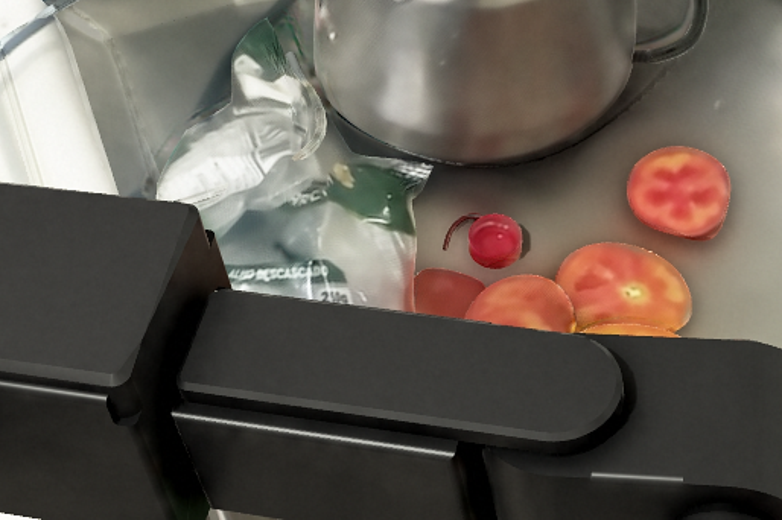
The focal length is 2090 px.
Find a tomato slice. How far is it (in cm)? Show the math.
Location: (691, 180)
Opposite edges: (628, 175), (728, 205)
Apparent size = √((728 - 628)² + (205 - 175)²) = 104 px
True size ≈ 5.7 cm
Distance = focal length × true size / apparent size = 2090 × 5.7 / 104 = 114.5 cm
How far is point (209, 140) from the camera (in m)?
1.115
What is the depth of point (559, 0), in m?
1.080
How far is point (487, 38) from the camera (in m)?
1.081
